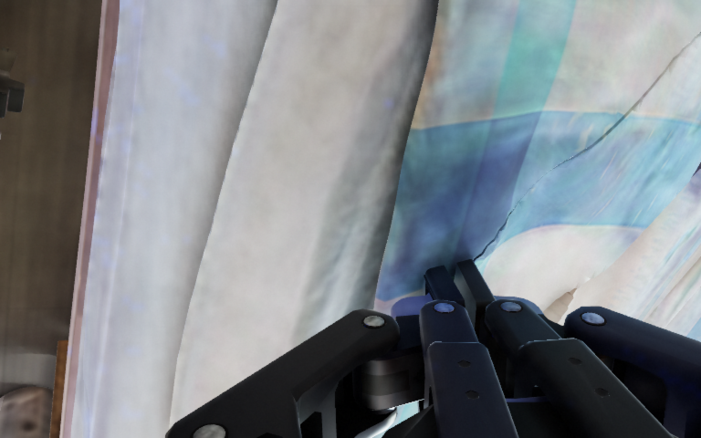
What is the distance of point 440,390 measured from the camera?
0.292 feet

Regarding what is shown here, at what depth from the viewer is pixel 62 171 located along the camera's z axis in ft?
3.892

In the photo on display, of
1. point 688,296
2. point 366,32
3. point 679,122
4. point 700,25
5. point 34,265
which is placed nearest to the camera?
point 366,32

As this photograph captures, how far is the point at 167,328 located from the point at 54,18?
3.594 ft

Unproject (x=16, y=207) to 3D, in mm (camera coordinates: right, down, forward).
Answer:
(-780, -27, 1183)

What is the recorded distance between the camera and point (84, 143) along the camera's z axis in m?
1.178

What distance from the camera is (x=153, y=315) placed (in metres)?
0.200

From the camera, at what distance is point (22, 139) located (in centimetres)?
112.0

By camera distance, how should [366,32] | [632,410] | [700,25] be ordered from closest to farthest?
[632,410] → [366,32] → [700,25]

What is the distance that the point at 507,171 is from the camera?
0.154 m

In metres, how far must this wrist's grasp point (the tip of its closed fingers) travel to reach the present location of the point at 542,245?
0.052

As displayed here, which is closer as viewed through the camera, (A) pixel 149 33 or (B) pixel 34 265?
(A) pixel 149 33

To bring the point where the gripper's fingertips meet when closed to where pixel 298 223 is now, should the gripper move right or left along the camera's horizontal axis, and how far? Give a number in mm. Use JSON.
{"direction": "left", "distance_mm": 48}

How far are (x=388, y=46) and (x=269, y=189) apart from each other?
5.5 cm

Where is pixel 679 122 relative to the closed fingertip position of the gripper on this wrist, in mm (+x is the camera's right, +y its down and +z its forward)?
(90, -56, 15)

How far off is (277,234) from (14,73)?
3.823 ft

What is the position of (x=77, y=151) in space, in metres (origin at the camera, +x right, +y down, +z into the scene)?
(-0.638, -0.157, 1.180)

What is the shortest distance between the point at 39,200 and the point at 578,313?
133.5 centimetres

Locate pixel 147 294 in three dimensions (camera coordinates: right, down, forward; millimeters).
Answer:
(-80, 30, 199)

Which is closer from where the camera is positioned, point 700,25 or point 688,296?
point 700,25

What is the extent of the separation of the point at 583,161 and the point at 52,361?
5.250 feet

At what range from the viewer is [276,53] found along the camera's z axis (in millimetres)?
141

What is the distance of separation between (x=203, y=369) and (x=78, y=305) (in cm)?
28.7

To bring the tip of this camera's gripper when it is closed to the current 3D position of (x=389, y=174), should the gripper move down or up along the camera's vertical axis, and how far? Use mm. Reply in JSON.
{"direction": "up", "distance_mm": 34}

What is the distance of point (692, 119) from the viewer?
192 mm

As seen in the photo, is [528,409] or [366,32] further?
[366,32]

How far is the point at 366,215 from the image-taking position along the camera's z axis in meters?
0.162
